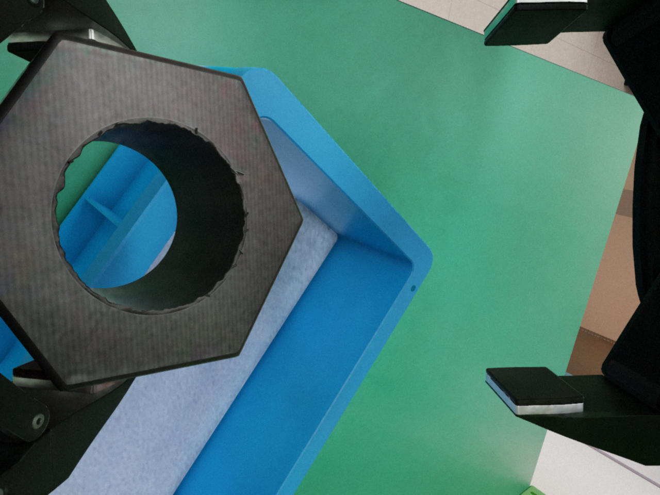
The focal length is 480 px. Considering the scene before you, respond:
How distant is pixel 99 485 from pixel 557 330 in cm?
83.6

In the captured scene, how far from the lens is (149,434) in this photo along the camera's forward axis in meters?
0.39

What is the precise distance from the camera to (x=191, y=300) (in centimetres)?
13.8

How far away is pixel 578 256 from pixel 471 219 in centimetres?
39.0

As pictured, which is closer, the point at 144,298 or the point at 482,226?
the point at 144,298

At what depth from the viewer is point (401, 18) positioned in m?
0.44

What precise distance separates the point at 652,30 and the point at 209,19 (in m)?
0.28

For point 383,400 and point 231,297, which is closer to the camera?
point 231,297

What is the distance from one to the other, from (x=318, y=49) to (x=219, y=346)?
1.036 ft

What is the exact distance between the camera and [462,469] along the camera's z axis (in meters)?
0.84

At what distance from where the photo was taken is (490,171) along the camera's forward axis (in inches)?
23.95

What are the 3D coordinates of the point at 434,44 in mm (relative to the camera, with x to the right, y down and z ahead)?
(105, -203, 476)

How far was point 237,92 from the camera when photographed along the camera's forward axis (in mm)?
141

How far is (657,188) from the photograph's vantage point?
0.548 ft

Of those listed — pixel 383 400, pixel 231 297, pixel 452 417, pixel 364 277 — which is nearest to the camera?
pixel 231 297

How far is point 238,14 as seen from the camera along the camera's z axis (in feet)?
1.12

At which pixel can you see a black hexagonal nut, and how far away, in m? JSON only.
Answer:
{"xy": [234, 268], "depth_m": 0.144}

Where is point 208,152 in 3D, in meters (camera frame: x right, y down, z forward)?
(-0.036, -0.029, 0.142)
